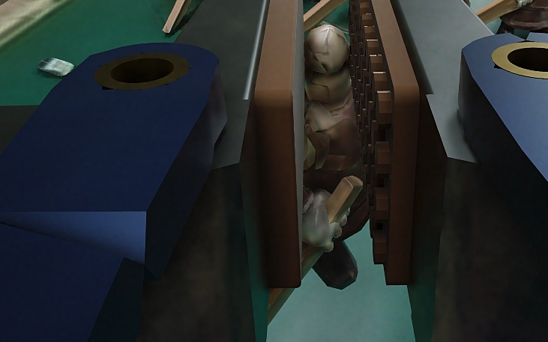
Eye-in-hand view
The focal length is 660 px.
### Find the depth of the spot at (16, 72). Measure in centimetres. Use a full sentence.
Relative to the camera, the spot at (16, 72) sits at a depth of 26.5 centimetres.

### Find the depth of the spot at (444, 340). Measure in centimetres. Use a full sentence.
Relative to the camera, the spot at (444, 340) sits at a depth of 4.8 centimetres.

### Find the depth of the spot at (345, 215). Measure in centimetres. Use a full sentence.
Relative to the camera, the spot at (345, 215) sits at a depth of 11.7 centimetres.

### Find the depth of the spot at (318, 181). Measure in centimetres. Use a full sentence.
Relative to the camera, the spot at (318, 181) sits at a depth of 11.6 centimetres.

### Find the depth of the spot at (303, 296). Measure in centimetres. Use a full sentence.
Relative to the camera, the spot at (303, 296) sits at a depth of 20.0 centimetres.

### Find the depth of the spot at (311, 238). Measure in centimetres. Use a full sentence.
Relative to the camera, the spot at (311, 238) sits at a depth of 11.4 centimetres.

